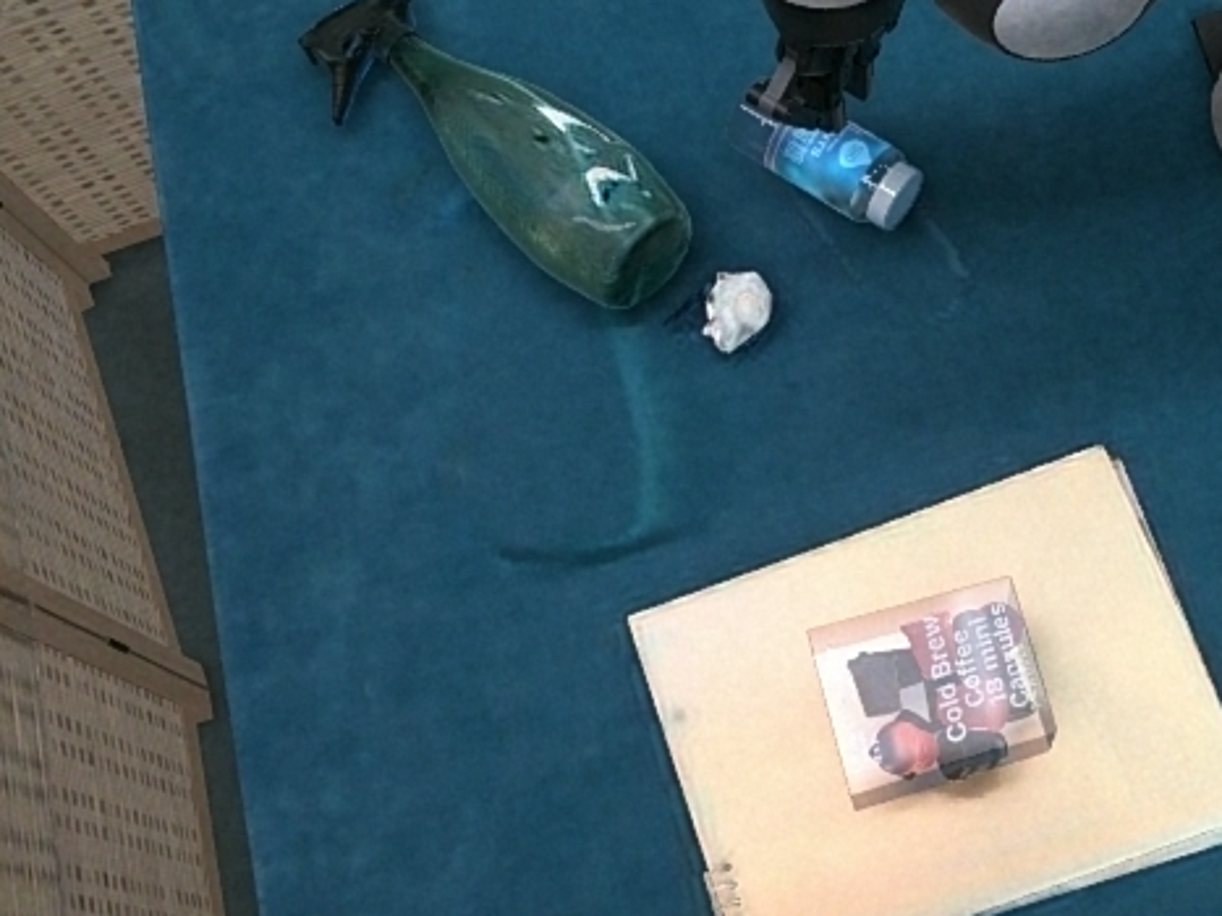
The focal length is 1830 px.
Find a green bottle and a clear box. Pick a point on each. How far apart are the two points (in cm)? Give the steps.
Green bottle: pixel (600, 208), depth ≈ 108.0 cm
Clear box: pixel (888, 721), depth ≈ 95.8 cm
Offset in the image plane ≈ 31.8 cm
Depth offset = 108.0 − 95.8 = 12.2 cm
Distance = √(offset in the image plane² + depth offset²) = √(31.8² + 12.2²) = 34.1 cm
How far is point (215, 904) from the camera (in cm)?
170.6
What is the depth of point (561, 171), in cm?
110.0
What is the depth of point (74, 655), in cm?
154.8
